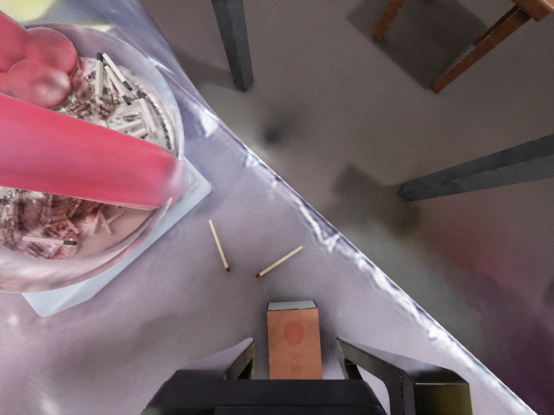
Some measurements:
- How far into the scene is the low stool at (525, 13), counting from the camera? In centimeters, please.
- 38.3 cm
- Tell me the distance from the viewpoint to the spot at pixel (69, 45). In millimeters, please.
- 103 mm
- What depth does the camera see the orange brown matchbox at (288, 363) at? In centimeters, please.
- 12.2 cm
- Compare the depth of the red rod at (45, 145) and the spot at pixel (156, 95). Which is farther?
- The spot at pixel (156, 95)
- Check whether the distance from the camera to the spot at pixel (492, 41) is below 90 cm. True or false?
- True
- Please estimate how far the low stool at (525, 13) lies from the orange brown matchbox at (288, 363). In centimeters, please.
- 76.5 cm
